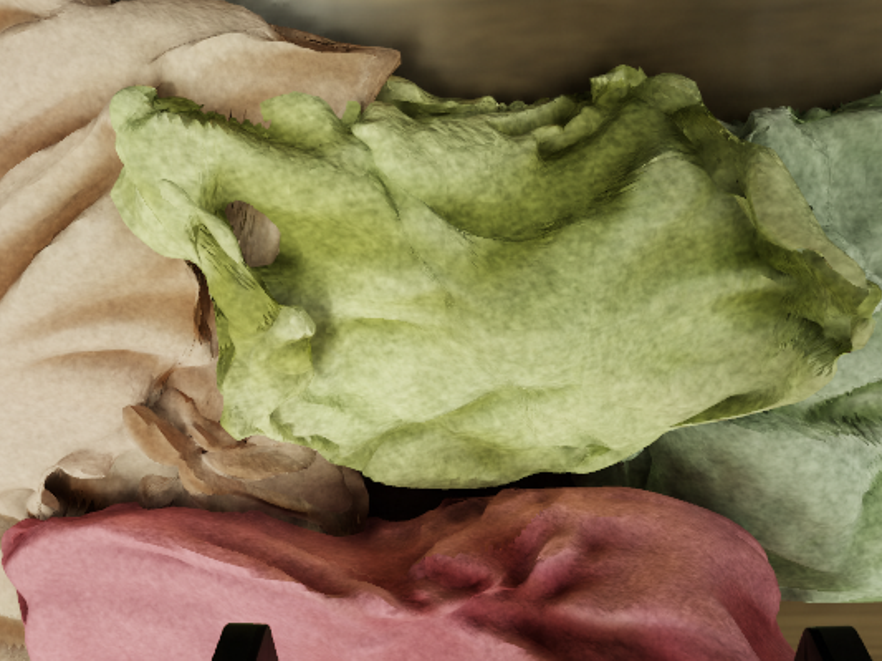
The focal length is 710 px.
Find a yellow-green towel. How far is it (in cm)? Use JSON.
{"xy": [419, 234], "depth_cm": 18.0}
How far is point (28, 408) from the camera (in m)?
0.193
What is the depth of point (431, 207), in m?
0.180
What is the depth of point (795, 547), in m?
0.239
